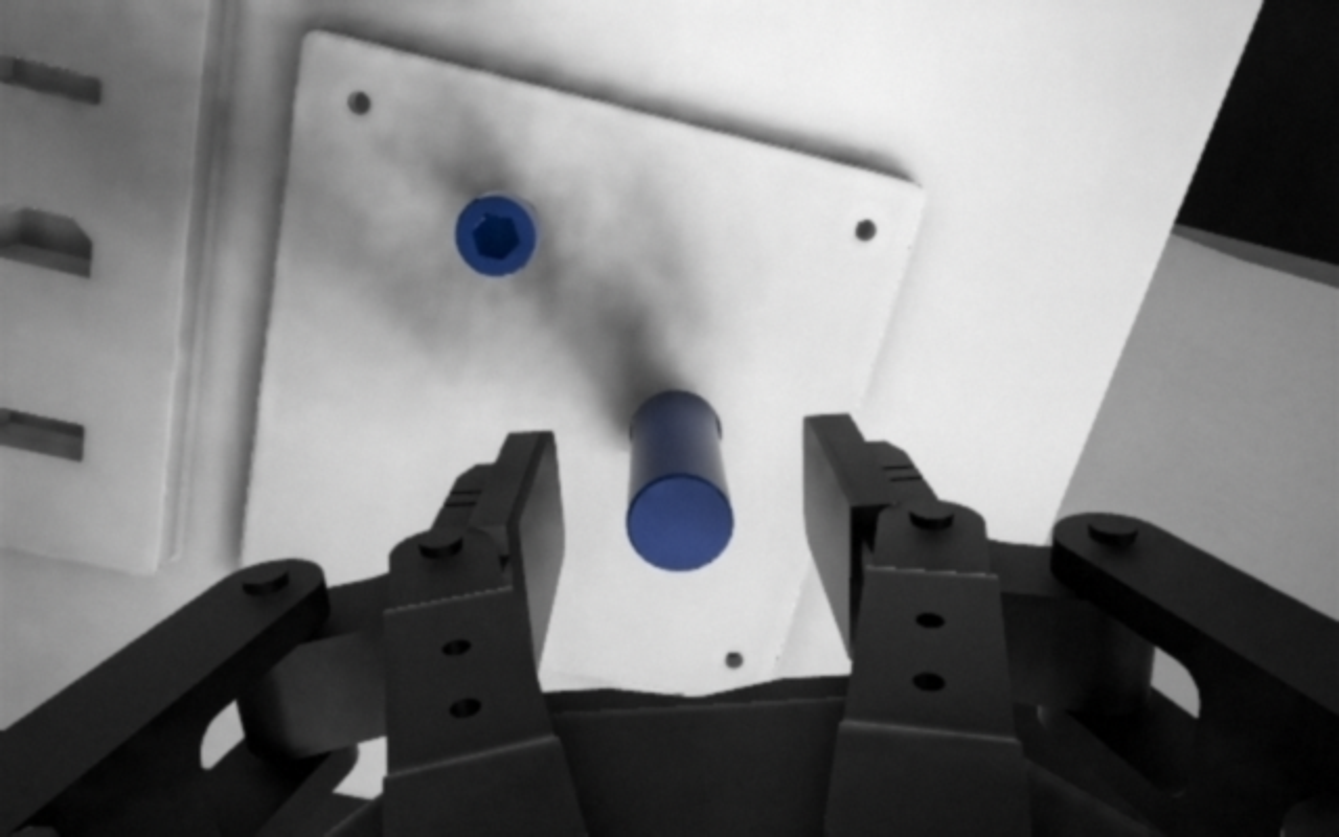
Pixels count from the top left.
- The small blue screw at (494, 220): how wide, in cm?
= 1.4
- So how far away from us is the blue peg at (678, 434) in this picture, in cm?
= 16.2
